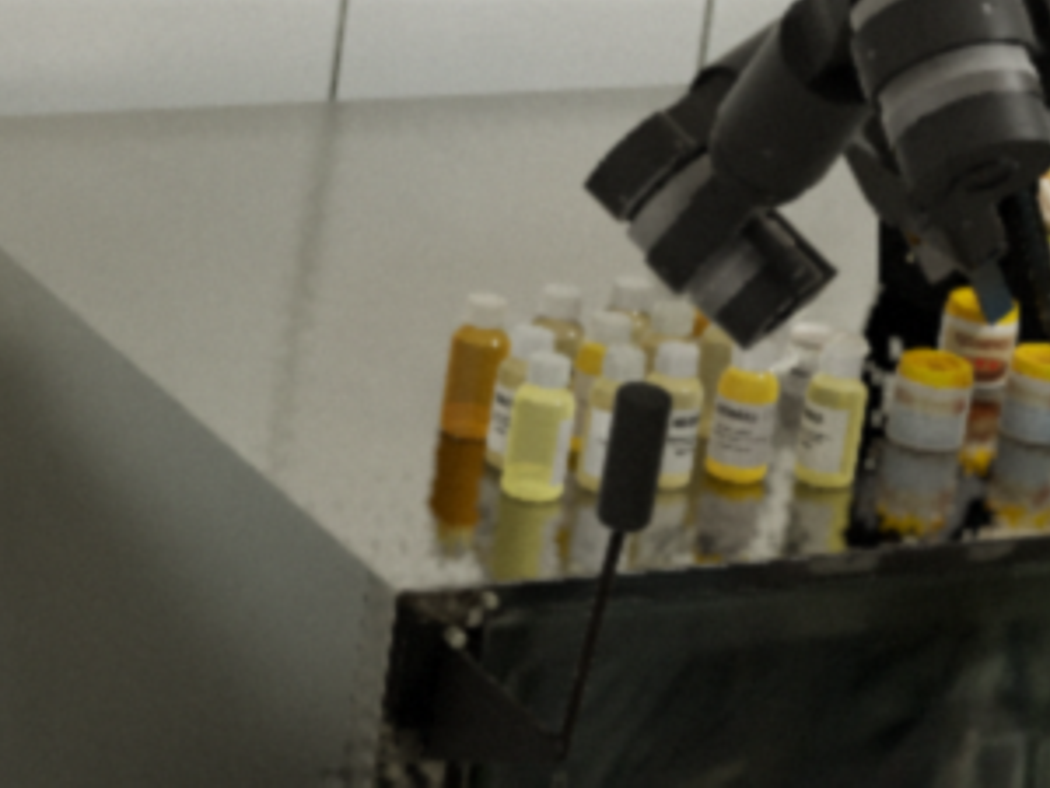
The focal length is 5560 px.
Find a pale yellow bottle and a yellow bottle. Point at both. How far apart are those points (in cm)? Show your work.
Pale yellow bottle: pixel (827, 397), depth ≈ 390.7 cm
Yellow bottle: pixel (729, 439), depth ≈ 390.1 cm
Gap in the image plane ≈ 7.5 cm
Depth gap = 390.7 − 390.1 = 0.6 cm
Distance = √(gap in the image plane² + depth gap²) = √(7.5² + 0.6²) = 7.5 cm
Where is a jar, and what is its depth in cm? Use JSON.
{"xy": [1027, 408], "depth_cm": 406.7}
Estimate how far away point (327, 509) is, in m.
3.75
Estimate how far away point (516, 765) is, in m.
3.72
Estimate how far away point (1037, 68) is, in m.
3.37
